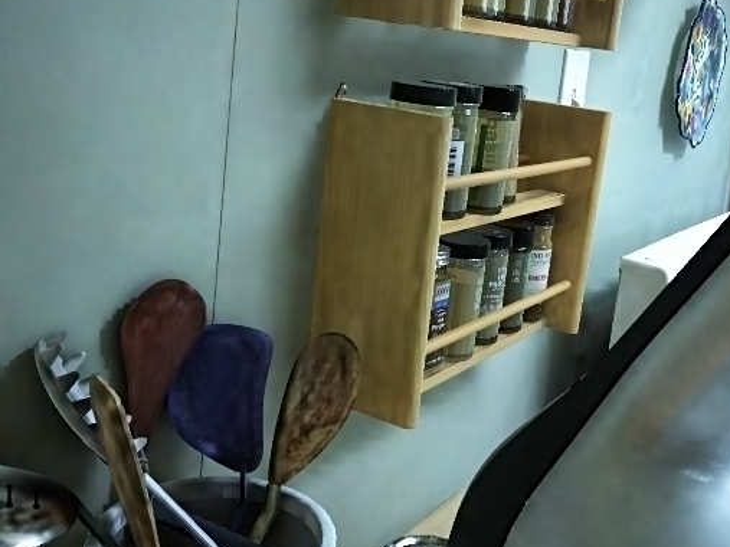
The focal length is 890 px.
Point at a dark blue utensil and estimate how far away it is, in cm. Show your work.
Pixel: (232, 399)
Opposite edges: (173, 422), (263, 431)
Span in the image = √((263 - 173)² + (431 - 422)²) = 90 px
Actual span ≈ 5.6 cm
Depth = focal length · actual span / span in the image = 890 · 5.6 / 90 = 55.4 cm
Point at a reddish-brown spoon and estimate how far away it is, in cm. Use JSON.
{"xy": [172, 330], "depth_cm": 55.1}
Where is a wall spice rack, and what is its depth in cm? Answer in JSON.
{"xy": [379, 186], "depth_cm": 63.2}
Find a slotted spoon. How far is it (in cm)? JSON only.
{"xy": [28, 500], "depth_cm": 41.6}
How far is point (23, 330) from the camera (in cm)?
46.5
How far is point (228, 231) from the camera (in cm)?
58.2
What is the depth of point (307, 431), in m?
0.567
